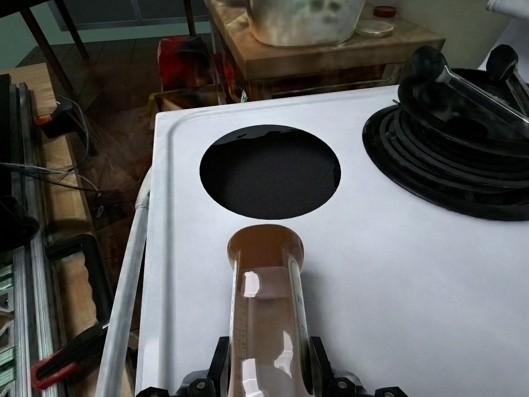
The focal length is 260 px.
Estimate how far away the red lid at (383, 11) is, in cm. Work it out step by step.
Real span ≈ 6.3 cm
Edges: (373, 10), (395, 13)
Apparent span = sqrt((395 - 373)^2 + (13 - 10)^2) = 22 px
Depth = focal length * real span / apparent span = 260 * 6.3 / 22 = 74.5 cm
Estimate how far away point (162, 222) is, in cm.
26.4
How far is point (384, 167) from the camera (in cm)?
32.7
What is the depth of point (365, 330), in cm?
20.6
